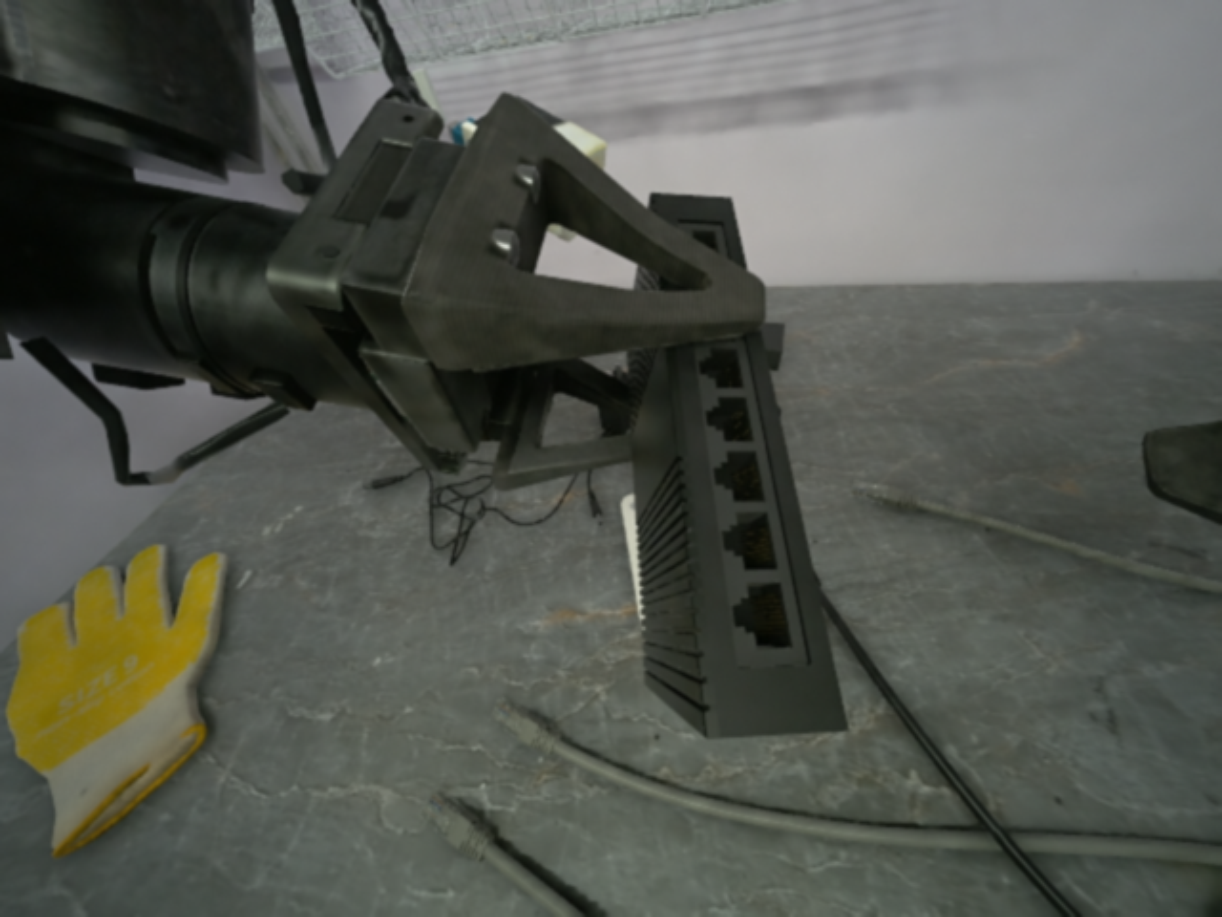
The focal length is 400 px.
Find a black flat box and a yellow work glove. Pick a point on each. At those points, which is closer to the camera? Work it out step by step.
Black flat box: at (722, 587), depth ≈ 7.7 cm
Yellow work glove: at (96, 702), depth ≈ 27.0 cm
Comparison: 7.7 < 27.0
Closer to the camera: black flat box
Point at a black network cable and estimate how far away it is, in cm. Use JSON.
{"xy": [970, 799], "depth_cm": 18.2}
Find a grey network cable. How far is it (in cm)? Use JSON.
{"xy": [862, 491], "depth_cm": 30.2}
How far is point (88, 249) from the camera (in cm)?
10.0
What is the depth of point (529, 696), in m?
0.247
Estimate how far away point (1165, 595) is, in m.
0.240
